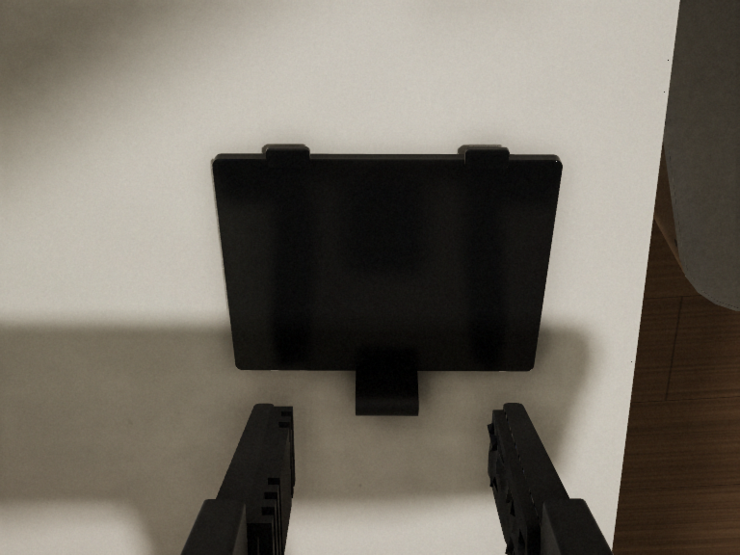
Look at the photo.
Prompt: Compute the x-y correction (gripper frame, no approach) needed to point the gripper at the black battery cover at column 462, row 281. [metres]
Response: Aligning the claw with the black battery cover at column 462, row 281 in the end effector's frame takes 0.014 m to the right and 0.030 m up.

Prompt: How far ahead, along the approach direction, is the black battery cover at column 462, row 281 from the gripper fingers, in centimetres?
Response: About 0.8 cm.

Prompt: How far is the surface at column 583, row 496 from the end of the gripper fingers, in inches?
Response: The surface at column 583, row 496 is 2.4 in away.

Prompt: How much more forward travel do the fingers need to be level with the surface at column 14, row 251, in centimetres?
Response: I'd say 0.9 cm.

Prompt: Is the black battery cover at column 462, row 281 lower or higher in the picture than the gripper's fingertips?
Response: The black battery cover at column 462, row 281 is higher in the picture.

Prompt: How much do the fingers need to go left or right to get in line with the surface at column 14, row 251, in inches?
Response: Looks like 2.7 in to the left.

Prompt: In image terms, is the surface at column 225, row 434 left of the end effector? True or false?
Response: true

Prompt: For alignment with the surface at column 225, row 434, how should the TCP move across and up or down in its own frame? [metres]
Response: The in-plane displacement from the gripper axis to the surface at column 225, row 434 amounts to 0.035 m to the left and 0.010 m down.

